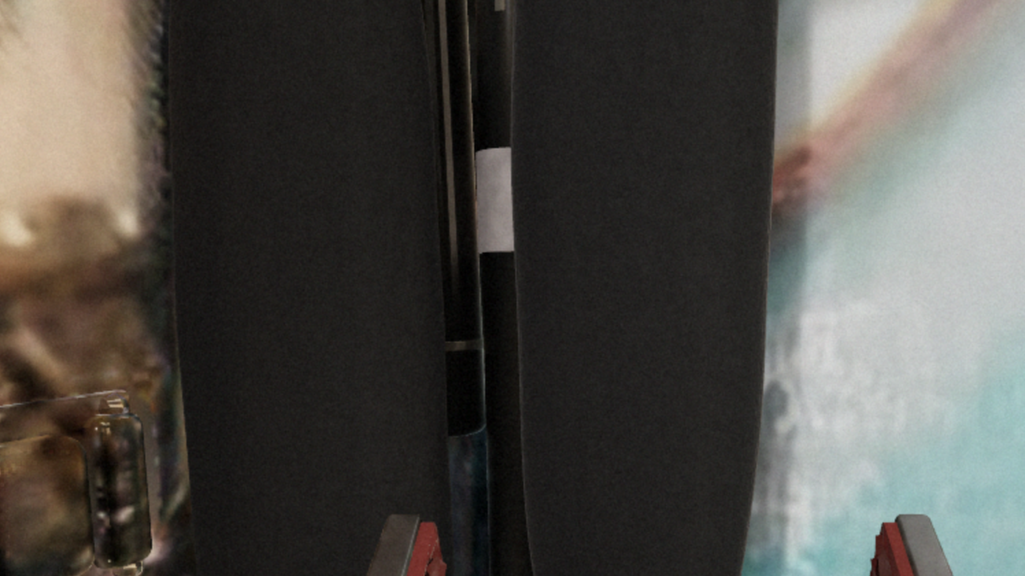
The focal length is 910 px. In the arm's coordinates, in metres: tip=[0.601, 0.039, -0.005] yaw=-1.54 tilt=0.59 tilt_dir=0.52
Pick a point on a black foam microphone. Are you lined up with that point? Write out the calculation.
Black foam microphone: at (650, 137)
Where the gripper would land: (713, 500)
Gap right in the picture ≈ -0.011 m
Gap up in the picture ≈ 0.070 m
Picture right, in the arm's axes = (cos(yaw), sin(yaw)) = (cos(-1.54), sin(-1.54)) = (0.031, -1.000)
Picture up, in the arm's axes = (-sin(yaw), cos(yaw)) = (1.000, 0.031)
Move = gap right × picture right + gap up × picture up = -0.011 × (0.031, -1.000) + 0.070 × (1.000, 0.031) = (0.070, 0.013) m
New position = tip + move = (0.601, 0.039) + (0.070, 0.013) = (0.671, 0.052) m
Length of the move = √(0.070² + 0.013²) = 0.071 m
Lined up (within 0.02 m)? 0.071 ≥ 0.02, so no
